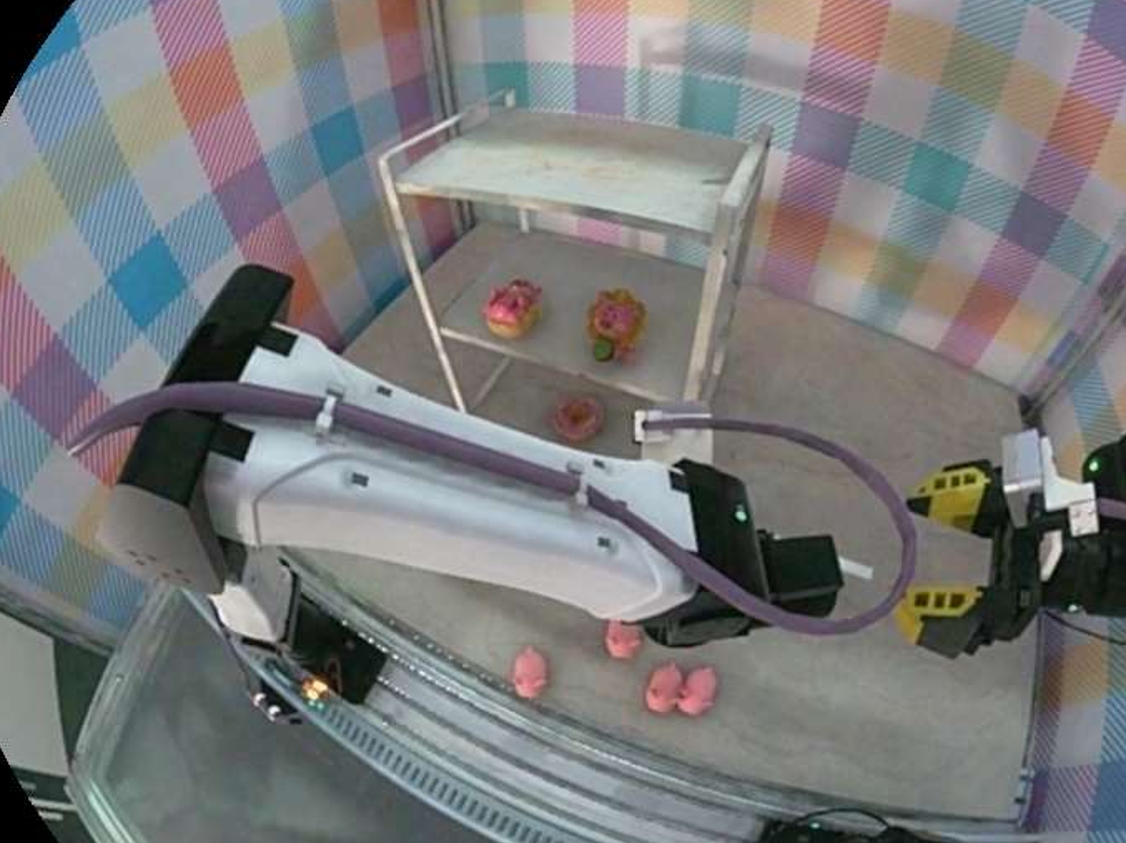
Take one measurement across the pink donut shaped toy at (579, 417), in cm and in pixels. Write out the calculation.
Real size: about 6.1 cm
Endpoints: (552, 417), (601, 417)
Apparent size = 601 - 552 = 49 px
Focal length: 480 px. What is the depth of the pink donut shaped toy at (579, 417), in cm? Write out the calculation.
Distance from the camera = focal length * real size / apparent size = 480 * 6.1 / 49 = 59.8 cm
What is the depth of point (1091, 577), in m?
0.183
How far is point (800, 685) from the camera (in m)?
0.426
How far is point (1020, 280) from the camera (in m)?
0.551
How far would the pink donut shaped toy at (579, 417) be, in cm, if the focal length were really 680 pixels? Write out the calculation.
Distance from the camera = focal length * real size / apparent size = 680 * 6.1 / 49 = 84.7 cm
